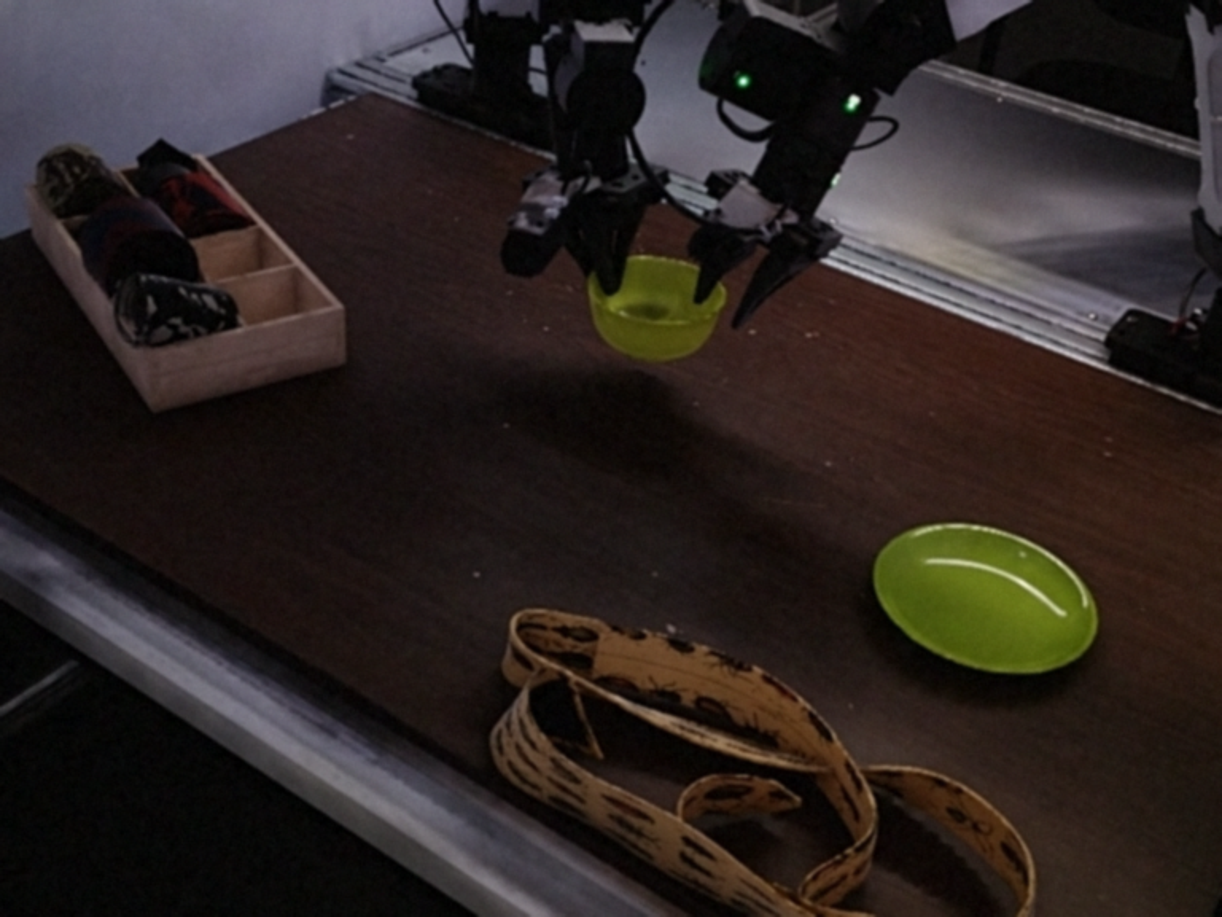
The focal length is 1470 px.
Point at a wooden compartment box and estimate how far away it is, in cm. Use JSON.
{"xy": [271, 336], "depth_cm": 113.7}
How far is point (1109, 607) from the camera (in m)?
1.029
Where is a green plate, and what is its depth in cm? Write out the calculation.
Pixel: (1031, 599)
Edge pixels: (875, 562), (1094, 635)
Apparent size = √((1094 - 875)² + (635 - 562)²) = 231 px
Real size ≈ 15.2 cm
Distance from the camera = focal length × real size / apparent size = 1470 × 15.2 / 231 = 96.7 cm
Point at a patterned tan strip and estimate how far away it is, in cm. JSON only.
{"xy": [591, 648], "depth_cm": 92.2}
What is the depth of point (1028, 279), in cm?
140.8
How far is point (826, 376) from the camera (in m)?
1.244
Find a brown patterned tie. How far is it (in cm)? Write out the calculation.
Pixel: (88, 172)
Edge pixels: (40, 197), (107, 164)
Apparent size = √((107 - 40)² + (197 - 164)²) = 75 px
Real size ≈ 6.2 cm
Distance from the camera = focal length × real size / apparent size = 1470 × 6.2 / 75 = 121.5 cm
